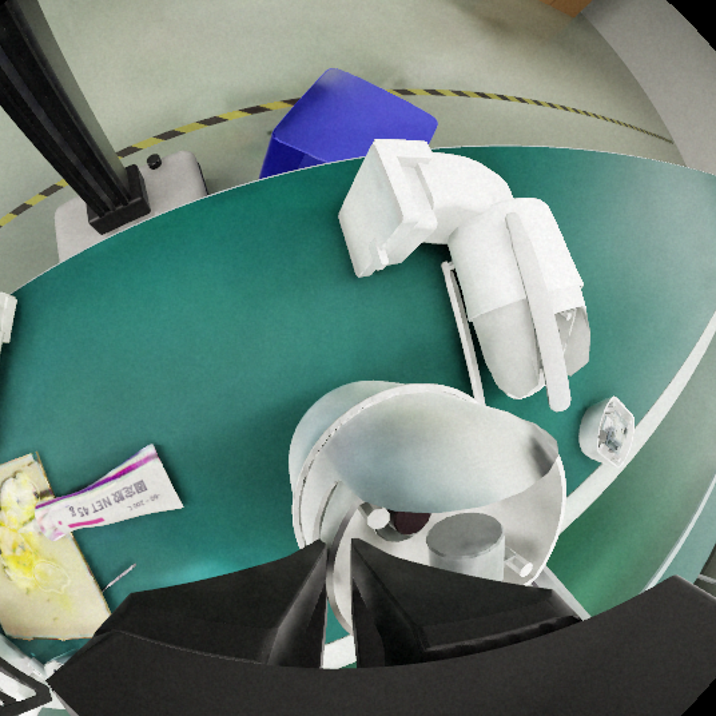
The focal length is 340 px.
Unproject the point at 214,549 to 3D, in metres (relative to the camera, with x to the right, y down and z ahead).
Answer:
(-0.110, 0.150, 0.219)

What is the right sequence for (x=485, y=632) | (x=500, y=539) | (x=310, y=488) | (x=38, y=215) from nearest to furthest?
(x=485, y=632), (x=500, y=539), (x=310, y=488), (x=38, y=215)

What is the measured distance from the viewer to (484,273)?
219mm

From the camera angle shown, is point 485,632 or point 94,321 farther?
point 94,321

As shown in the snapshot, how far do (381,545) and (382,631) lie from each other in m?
0.10

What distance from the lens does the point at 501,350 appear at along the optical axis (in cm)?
22.4

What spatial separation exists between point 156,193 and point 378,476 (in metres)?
0.97

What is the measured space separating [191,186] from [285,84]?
71.8cm

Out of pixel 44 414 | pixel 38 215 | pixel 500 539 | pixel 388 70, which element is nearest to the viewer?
pixel 500 539

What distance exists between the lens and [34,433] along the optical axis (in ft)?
0.59

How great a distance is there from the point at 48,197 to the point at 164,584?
1365 millimetres

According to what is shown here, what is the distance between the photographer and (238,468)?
0.751 feet

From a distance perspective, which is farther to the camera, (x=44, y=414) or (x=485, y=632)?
(x=44, y=414)

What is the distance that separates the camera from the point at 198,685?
16 mm

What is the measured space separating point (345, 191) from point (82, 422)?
28.4cm

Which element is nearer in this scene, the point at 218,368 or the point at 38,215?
the point at 218,368

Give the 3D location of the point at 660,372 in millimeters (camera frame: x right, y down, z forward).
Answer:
(497, 19, 400)

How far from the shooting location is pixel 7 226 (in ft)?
2.32

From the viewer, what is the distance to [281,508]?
0.24m

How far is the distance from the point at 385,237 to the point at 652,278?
0.53 m

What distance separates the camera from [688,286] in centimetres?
47.1

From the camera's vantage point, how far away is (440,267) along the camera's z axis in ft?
0.93

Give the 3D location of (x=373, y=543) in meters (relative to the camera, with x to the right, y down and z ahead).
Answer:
(0.007, 0.076, 0.125)
